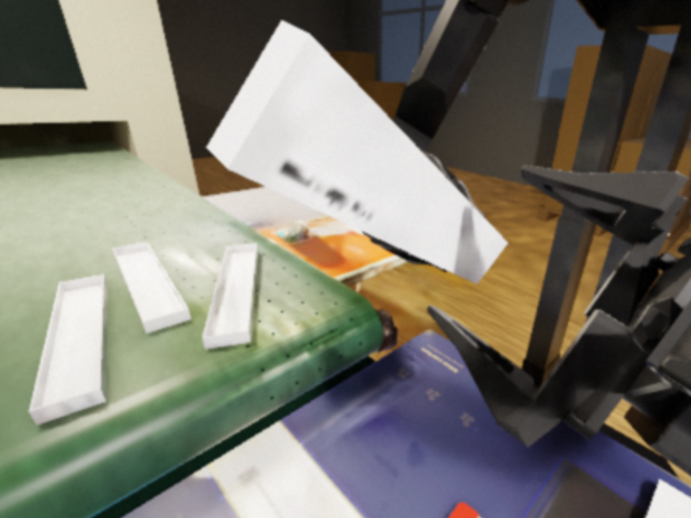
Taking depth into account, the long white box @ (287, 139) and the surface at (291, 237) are 793 millimeters apart.
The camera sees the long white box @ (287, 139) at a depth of 149 millimeters.
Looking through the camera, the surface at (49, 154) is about 1720 millimeters away.
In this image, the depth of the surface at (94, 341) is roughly 549 millimeters.
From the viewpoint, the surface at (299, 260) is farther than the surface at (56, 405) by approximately 316 millimeters.
